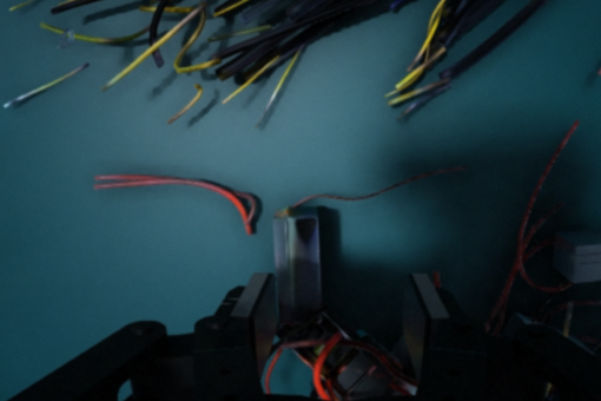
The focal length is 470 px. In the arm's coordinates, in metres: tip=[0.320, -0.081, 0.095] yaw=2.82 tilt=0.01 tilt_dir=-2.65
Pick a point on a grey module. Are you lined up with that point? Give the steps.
Grey module: at (292, 273)
Going straight down, the gripper lands at: (339, 247)
Error right in the picture ≈ -0.019 m
Error up in the picture ≈ 0.000 m
Picture right, in the arm's axes = (cos(yaw), sin(yaw)) = (cos(2.82), sin(2.82)) = (-0.949, 0.316)
Picture up, in the arm's axes = (-sin(yaw), cos(yaw)) = (-0.316, -0.949)
Move = error right * picture right + error up * picture up = -0.019 * (-0.949, 0.316) + 0.000 * (-0.316, -0.949) = (0.018, -0.006) m
Goal = tip + move = (0.320, -0.081) + (0.018, -0.006) = (0.338, -0.087) m
Distance to move = sqrt(0.018^2 + (-0.006)^2) = 0.019 m
Lined up (within 0.02 m)? 0.019 < 0.02, so yes
